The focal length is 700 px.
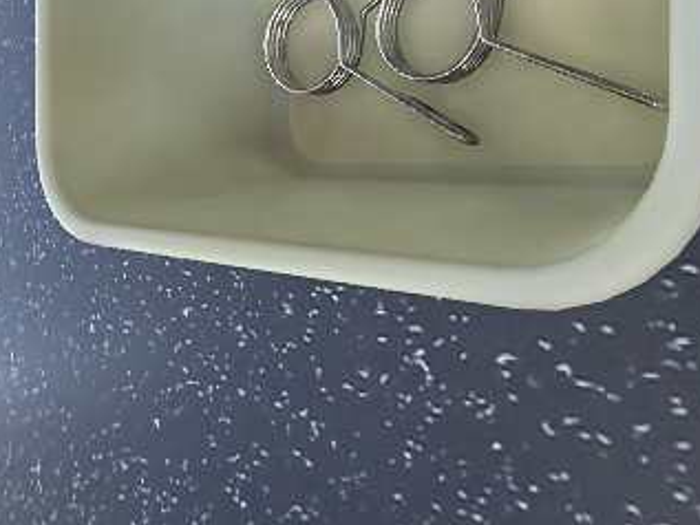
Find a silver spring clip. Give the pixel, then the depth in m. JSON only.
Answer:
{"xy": [350, 34], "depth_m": 0.361}

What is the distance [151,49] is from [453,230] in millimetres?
199

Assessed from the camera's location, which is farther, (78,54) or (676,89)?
(78,54)

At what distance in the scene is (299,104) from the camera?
0.403 meters

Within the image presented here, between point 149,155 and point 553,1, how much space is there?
0.676 ft

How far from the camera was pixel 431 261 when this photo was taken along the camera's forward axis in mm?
198

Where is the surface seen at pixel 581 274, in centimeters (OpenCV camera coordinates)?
(5.4, 0.2, 17.3)

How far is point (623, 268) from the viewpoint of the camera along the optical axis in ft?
0.548

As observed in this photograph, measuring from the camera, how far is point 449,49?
1.126 feet

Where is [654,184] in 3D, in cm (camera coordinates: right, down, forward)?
(6.7, -1.8, 16.2)

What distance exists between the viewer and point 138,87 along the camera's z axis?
0.339 meters

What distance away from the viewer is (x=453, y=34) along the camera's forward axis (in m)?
0.341

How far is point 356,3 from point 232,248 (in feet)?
0.635

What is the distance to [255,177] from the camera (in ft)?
1.263

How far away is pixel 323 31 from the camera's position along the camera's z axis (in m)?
0.386

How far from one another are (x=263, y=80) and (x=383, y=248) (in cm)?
22.2

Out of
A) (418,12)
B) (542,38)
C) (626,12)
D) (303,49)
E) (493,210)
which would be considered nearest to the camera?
(493,210)

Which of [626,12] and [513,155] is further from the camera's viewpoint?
[513,155]
